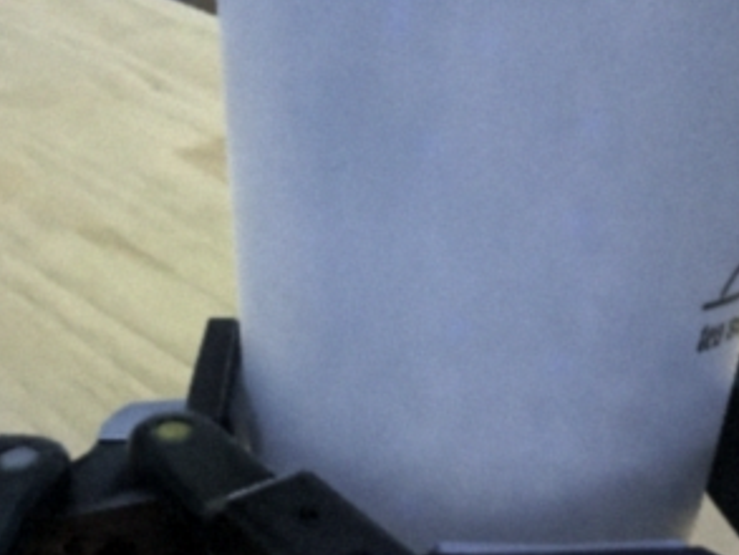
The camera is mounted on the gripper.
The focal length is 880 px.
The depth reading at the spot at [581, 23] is 0.092 m.
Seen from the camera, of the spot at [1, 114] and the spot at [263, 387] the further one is the spot at [1, 114].
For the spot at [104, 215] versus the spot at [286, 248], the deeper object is the spot at [104, 215].
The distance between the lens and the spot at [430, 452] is 0.110 m.
